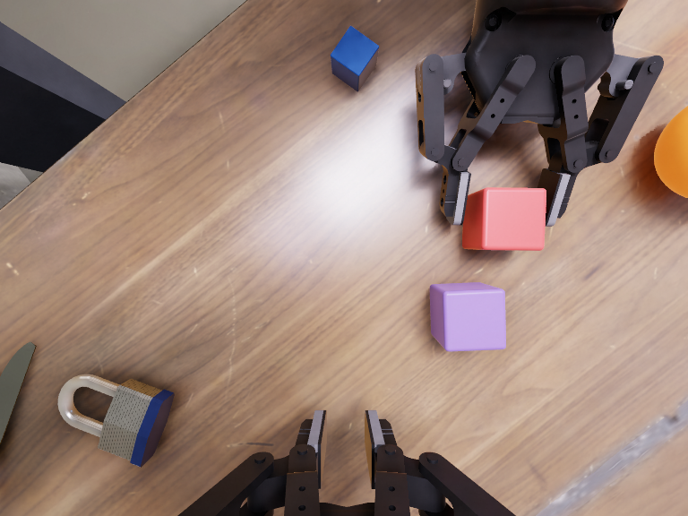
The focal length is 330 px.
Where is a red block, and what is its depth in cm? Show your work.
Position in the image: (507, 207)
Opposite edges: (503, 249), (504, 188)
Span in pixels = sqrt((504 - 503)^2 + (249 - 188)^2) = 61 px
Actual span: about 4.0 cm
Depth = focal length * actual span / span in pixels = 330 * 4.0 / 61 = 21.6 cm
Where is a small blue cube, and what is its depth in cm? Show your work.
Position in the image: (356, 51)
Opposite edges: (339, 79), (368, 38)
Span in pixels = sqrt((368 - 339)^2 + (79 - 38)^2) = 50 px
Actual span: about 3.4 cm
Depth = focal length * actual span / span in pixels = 330 * 3.4 / 50 = 22.4 cm
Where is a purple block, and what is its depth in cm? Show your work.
Position in the image: (460, 316)
Opposite edges: (430, 317), (505, 315)
Span in pixels = sqrt((505 - 430)^2 + (317 - 315)^2) = 75 px
Actual span: about 5.2 cm
Depth = focal length * actual span / span in pixels = 330 * 5.2 / 75 = 22.9 cm
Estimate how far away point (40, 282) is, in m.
0.263
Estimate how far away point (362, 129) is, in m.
0.253
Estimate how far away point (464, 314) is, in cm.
21.7
